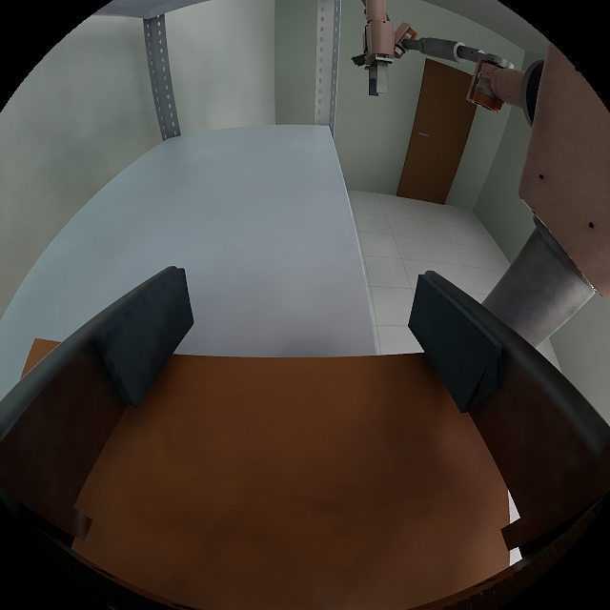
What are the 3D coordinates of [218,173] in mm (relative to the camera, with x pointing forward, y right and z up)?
(276, -111, 169)

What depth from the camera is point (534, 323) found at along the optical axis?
11.35 inches

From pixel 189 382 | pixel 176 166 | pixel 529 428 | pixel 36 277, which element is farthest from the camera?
pixel 176 166

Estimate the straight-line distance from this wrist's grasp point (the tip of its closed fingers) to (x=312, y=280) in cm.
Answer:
8.7

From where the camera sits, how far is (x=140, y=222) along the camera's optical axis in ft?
0.70

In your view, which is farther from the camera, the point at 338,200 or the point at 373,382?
the point at 338,200

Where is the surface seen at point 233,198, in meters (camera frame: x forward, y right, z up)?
(0.233, -0.073, 0.110)

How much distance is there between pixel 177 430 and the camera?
54 mm

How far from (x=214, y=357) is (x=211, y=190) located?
24.4 cm

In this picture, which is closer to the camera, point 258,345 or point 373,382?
point 373,382

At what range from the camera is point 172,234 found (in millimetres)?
197

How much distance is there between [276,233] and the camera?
7.76 inches

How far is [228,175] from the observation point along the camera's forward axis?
271 mm

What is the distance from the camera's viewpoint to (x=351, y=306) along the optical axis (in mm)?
155

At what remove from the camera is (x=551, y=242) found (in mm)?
217

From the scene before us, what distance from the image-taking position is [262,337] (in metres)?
0.14

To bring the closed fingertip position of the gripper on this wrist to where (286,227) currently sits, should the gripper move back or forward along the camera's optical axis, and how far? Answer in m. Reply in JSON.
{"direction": "forward", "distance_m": 0.121}

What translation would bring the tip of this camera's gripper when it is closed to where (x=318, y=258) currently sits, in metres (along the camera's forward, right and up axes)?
(0.099, 0.012, 0.032)

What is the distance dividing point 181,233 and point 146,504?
207 mm

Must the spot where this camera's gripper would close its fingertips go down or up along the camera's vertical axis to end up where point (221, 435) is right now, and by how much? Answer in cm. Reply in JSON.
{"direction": "down", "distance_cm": 3.6}

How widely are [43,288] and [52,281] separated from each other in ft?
0.05

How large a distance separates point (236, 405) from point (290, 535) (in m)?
0.04

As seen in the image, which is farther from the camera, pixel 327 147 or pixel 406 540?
pixel 327 147

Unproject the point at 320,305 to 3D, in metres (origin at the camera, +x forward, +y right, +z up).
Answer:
(0.154, 0.010, 0.000)

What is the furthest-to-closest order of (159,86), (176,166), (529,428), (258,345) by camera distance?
(159,86) > (176,166) > (258,345) > (529,428)

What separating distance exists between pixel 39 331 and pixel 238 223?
0.705 ft

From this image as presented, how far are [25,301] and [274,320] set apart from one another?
288 mm
